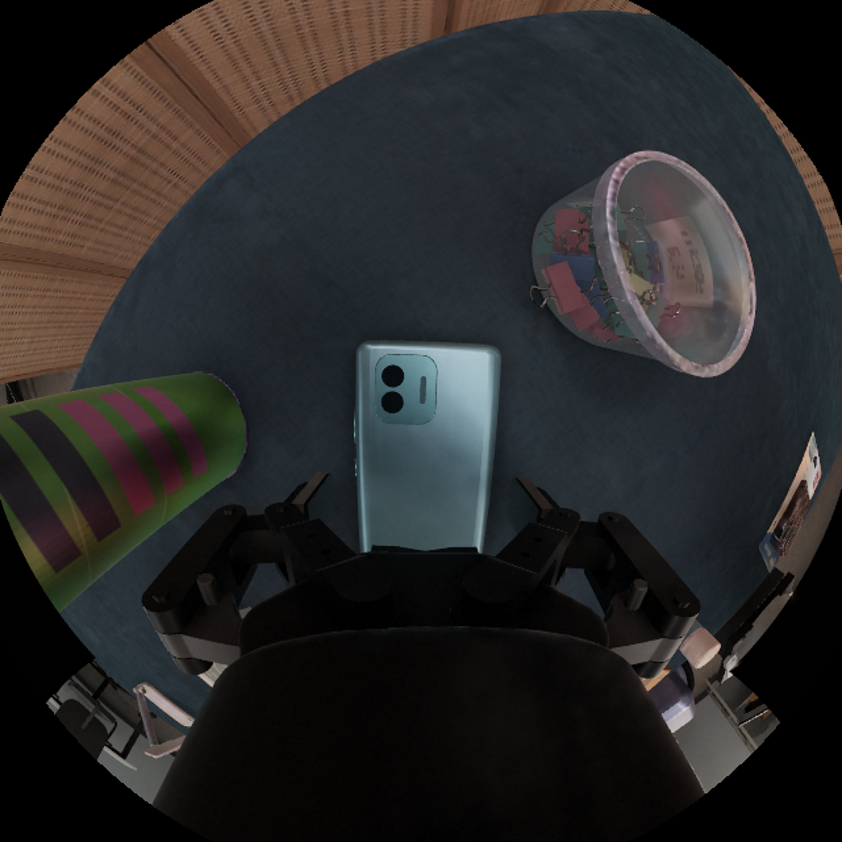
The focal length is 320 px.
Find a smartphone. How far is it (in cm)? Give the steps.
Pixel: (437, 421)
Edge pixels: (356, 445), (494, 449)
Size in the image = √((494 − 356)² + (449 − 445)²) = 138 px
True size ≈ 7.2 cm
Depth = focal length × true size / size in the image = 320 × 7.2 / 138 = 16.7 cm
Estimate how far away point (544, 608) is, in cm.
6.1
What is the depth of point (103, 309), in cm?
61.9
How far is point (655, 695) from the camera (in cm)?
31.4
